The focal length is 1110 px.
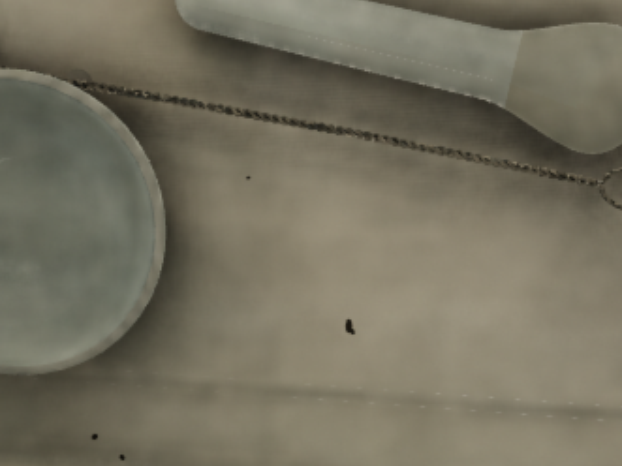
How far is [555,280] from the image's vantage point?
243mm

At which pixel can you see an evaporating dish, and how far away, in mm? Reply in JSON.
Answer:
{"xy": [55, 248], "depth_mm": 255}

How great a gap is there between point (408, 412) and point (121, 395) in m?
0.07

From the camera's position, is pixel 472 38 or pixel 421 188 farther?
pixel 421 188

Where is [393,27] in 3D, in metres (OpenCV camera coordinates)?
(0.017, -0.041, 0.219)

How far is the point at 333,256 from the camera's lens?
249mm

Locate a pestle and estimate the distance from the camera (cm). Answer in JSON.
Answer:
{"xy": [611, 66], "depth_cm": 20.6}

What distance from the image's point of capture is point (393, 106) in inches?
9.41

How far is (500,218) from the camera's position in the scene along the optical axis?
0.792 feet

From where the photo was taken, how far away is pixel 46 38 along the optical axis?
24.7cm

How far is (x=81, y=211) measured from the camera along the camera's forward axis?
252 mm

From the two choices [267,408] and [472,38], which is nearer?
[472,38]

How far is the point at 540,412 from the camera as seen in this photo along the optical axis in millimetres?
252

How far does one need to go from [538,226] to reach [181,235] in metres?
0.08

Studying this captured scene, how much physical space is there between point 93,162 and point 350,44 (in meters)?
0.07

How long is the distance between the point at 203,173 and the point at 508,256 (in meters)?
0.07

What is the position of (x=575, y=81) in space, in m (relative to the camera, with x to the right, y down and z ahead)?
(0.051, -0.029, 0.208)

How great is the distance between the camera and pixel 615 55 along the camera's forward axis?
207 millimetres
